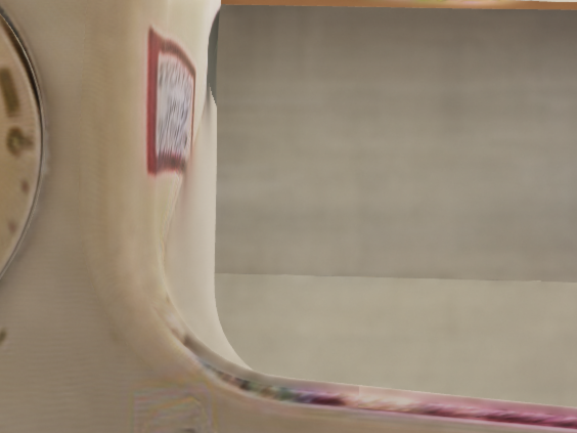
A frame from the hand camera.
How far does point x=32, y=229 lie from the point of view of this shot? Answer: 0.134 m.
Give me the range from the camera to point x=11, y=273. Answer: 0.132 m.
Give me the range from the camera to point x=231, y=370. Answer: 0.131 m.
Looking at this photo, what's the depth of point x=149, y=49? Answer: 0.147 m.
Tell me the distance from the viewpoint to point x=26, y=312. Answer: 0.131 m.
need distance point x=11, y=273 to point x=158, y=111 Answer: 0.038 m.
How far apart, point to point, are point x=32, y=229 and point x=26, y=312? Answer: 0.013 m.
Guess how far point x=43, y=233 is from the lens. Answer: 0.133 m.
